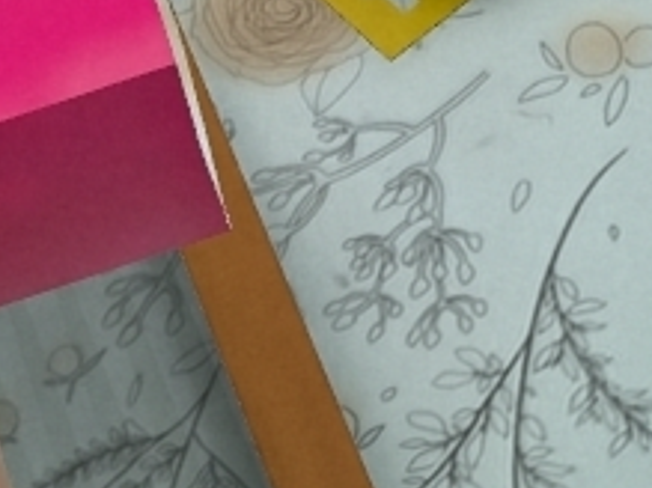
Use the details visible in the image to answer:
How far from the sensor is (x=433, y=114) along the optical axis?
0.42 m

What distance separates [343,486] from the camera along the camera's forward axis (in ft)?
1.18

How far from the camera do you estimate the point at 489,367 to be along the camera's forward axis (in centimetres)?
39.2

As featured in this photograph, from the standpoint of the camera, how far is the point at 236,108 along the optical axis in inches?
16.81

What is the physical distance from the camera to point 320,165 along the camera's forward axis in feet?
1.37

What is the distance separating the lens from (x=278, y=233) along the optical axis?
0.41 m

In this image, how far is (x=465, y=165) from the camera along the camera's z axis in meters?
0.41

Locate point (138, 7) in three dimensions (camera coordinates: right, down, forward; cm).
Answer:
(-1.8, -2.2, 20.0)

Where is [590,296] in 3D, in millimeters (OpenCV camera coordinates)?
(49, 10, 396)

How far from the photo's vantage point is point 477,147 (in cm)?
41.5

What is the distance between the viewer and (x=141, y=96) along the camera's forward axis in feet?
0.66
